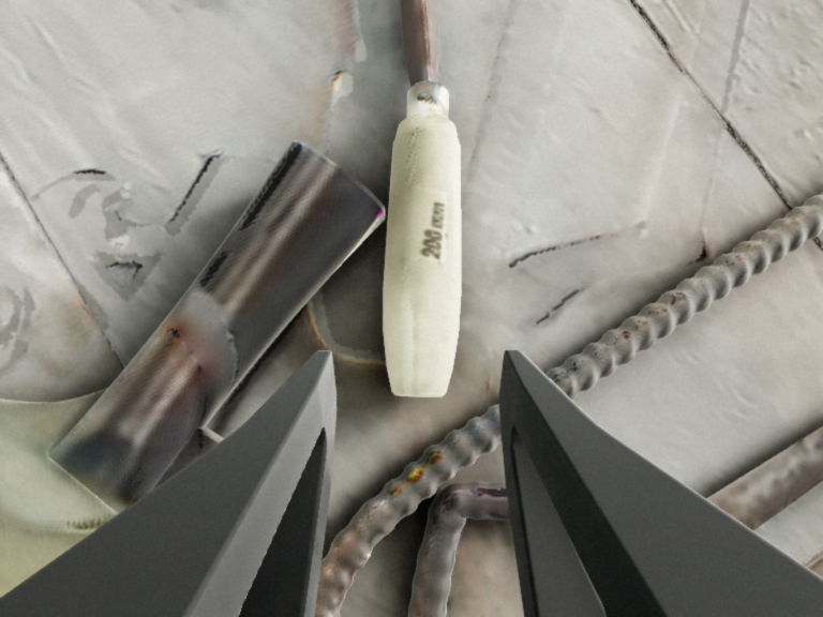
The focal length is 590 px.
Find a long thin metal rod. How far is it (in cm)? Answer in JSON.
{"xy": [742, 264], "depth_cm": 17.3}
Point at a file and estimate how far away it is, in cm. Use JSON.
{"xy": [415, 206], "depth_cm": 16.5}
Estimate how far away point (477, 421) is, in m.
0.167
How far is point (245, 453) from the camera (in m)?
0.074
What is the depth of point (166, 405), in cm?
15.4
